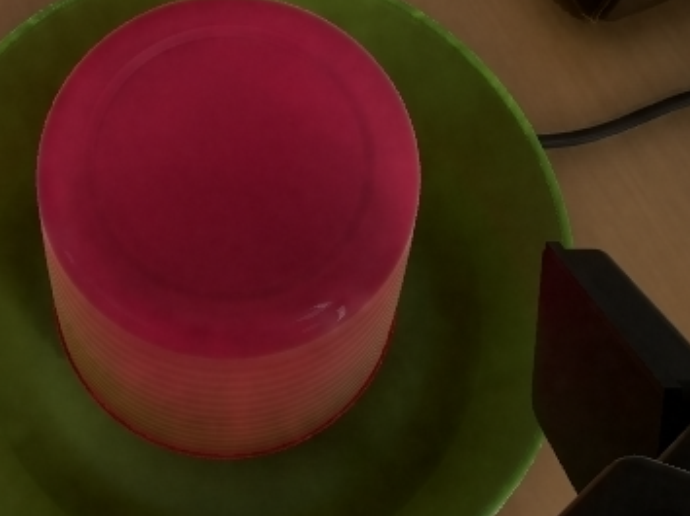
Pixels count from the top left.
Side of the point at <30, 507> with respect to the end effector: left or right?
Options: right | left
left
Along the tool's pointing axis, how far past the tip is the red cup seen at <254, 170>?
2.1 centimeters
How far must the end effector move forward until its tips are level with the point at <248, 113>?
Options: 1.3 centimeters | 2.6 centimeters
2.6 centimeters
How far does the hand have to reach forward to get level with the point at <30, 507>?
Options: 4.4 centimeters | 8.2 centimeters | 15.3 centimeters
4.4 centimeters
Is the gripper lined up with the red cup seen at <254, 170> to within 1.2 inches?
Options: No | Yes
Yes
